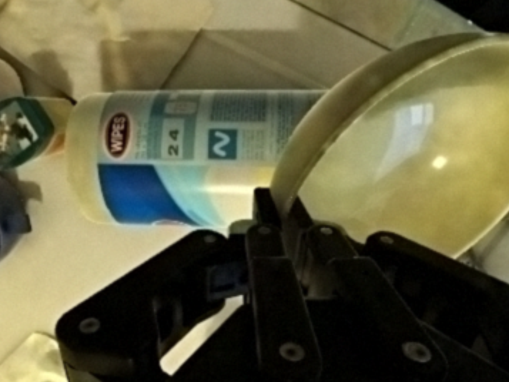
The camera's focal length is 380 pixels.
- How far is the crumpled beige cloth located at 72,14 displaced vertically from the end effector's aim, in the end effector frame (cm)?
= up by 7.6
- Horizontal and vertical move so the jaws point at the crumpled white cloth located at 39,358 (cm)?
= left by 23.1; down by 27.1
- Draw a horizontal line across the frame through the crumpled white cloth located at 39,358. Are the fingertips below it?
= no
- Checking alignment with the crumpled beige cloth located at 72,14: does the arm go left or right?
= left
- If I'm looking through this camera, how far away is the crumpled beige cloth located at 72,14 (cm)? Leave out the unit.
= 32.4
